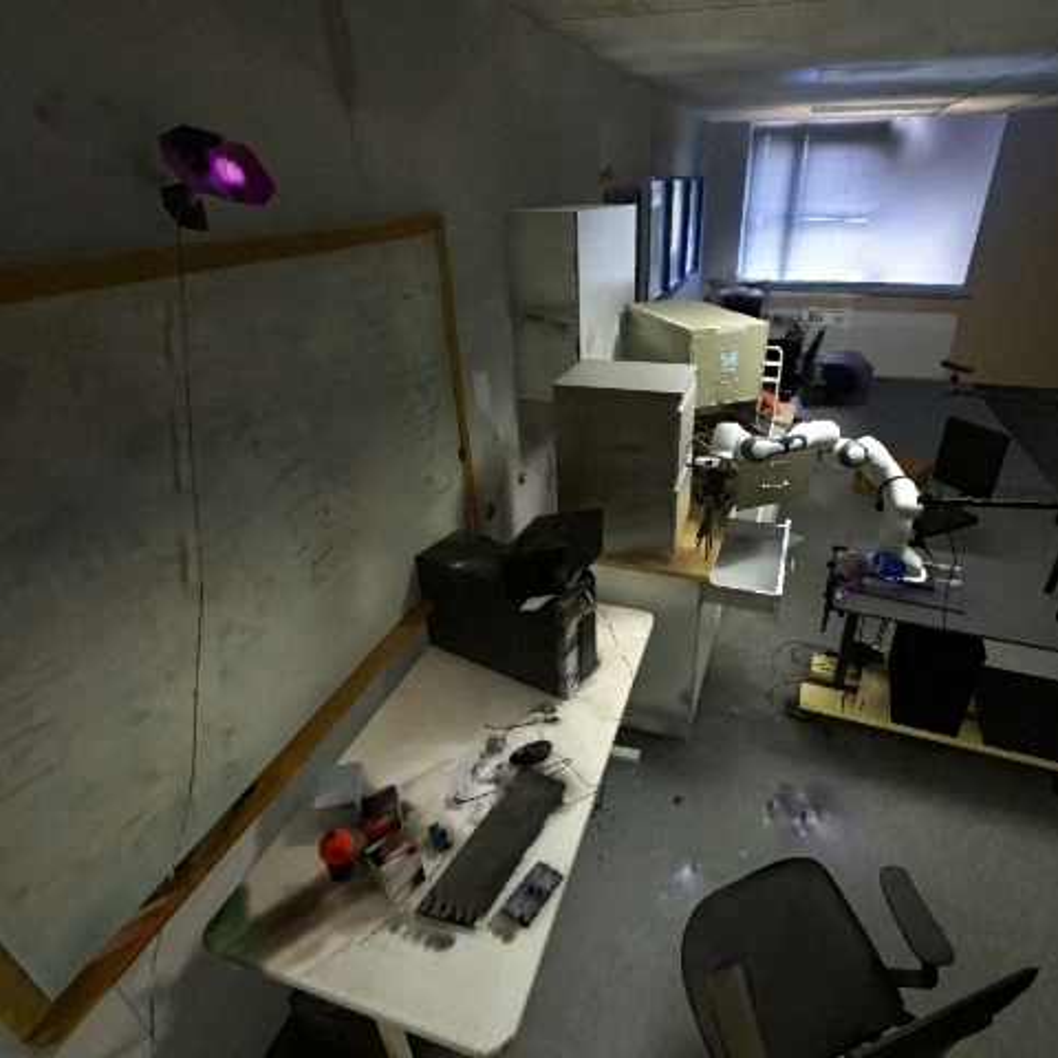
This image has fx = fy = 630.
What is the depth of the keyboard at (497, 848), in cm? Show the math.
Physical span ≈ 44.5 cm
Edge pixels: (445, 921), (550, 777)
Span in the image = √((550 − 445)² + (921 − 777)²) = 178 px
Depth = focal length × physical span / span in the image = 630 × 44.5 / 178 = 157.5 cm
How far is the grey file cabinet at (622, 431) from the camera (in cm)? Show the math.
Physical span ≈ 76.2 cm
Edge pixels: (615, 555), (626, 362)
Span in the image = √((626 − 615)² + (555 − 362)²) = 193 px
Depth = focal length × physical span / span in the image = 630 × 76.2 / 193 = 248.7 cm
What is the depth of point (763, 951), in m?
1.635
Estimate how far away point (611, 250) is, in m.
2.918
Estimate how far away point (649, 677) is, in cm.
274.4
